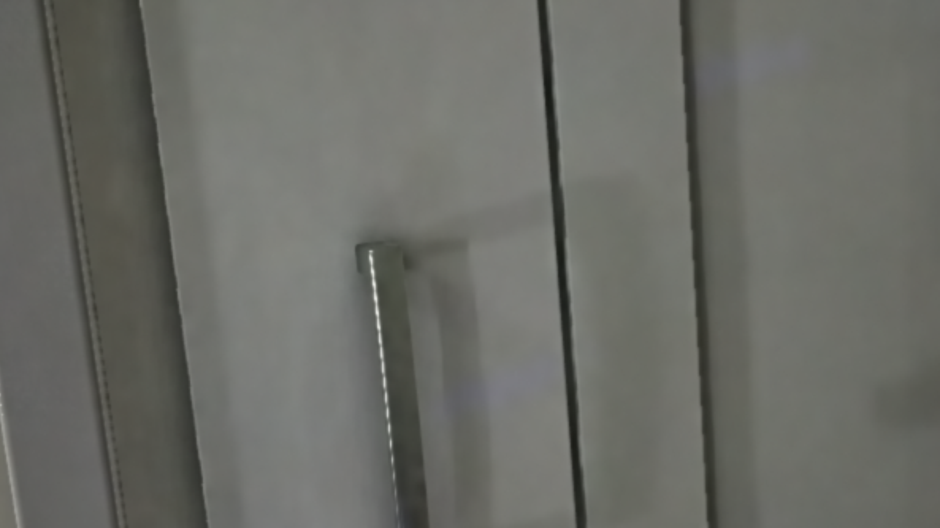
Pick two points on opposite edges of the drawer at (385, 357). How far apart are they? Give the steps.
Real span ≈ 16.3 cm
Endpoints: (188, 372), (562, 344)
Span in pixels = sqrt((562 - 188)^2 + (372 - 344)^2) = 375 px
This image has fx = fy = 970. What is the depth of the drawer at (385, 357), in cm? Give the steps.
Distance from the camera = focal length * real span / span in pixels = 970 * 16.3 / 375 = 42.2 cm
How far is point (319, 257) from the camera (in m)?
0.404
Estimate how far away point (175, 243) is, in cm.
39.1
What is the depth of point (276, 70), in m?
0.392
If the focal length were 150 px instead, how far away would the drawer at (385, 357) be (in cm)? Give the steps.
Distance from the camera = focal length * real span / span in pixels = 150 * 16.3 / 375 = 6.5 cm
